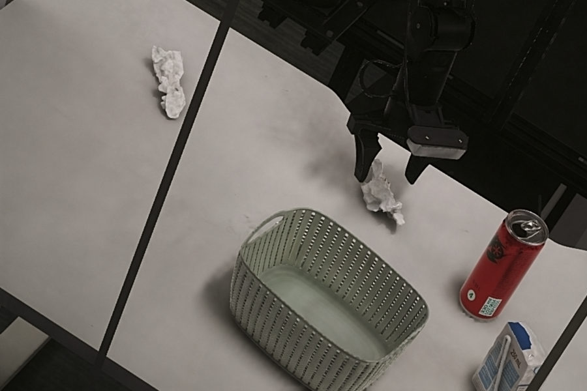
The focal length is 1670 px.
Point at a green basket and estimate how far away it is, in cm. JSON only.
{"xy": [288, 326], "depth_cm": 183.7}
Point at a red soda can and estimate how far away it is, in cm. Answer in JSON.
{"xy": [479, 298], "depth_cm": 202.7}
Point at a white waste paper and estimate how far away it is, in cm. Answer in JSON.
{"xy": [381, 195], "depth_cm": 211.3}
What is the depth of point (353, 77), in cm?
262.6
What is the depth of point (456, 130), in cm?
201.8
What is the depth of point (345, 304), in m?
1.983
